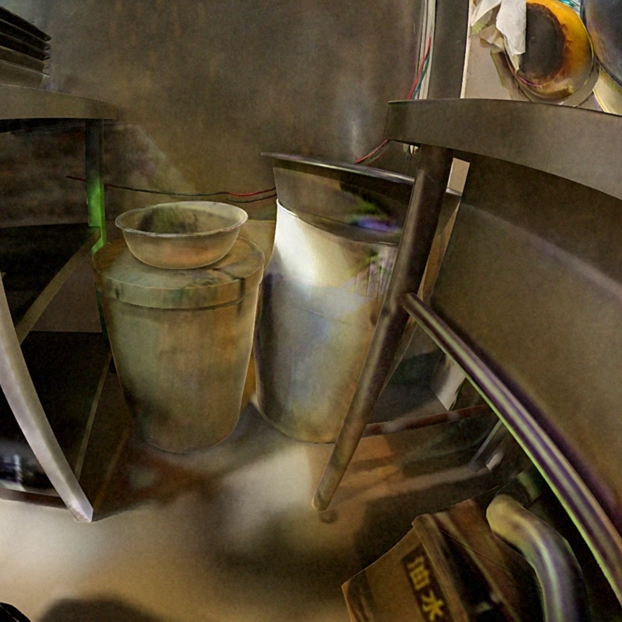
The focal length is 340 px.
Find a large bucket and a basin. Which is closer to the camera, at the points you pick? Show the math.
Large bucket: pixel (178, 345), depth ≈ 61.7 cm
Basin: pixel (193, 228), depth ≈ 77.9 cm
Depths: 61.7 < 77.9
Answer: large bucket
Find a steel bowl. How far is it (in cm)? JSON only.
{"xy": [371, 215], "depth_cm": 54.0}
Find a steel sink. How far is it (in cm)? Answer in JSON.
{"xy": [562, 281], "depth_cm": 20.3}
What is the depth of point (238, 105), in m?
0.795
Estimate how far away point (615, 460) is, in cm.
13.5
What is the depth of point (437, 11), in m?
0.650
